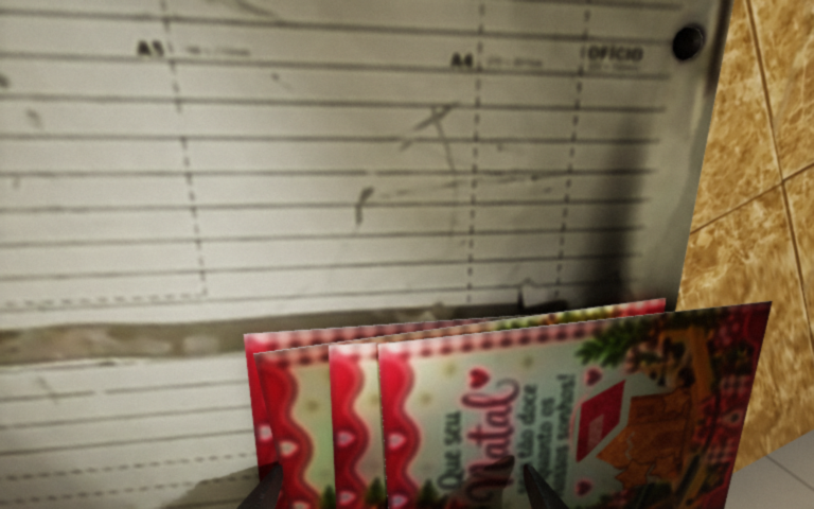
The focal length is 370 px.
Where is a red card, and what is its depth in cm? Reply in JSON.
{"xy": [359, 483], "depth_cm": 13.5}
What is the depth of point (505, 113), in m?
0.115
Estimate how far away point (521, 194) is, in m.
0.122
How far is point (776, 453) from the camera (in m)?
1.367
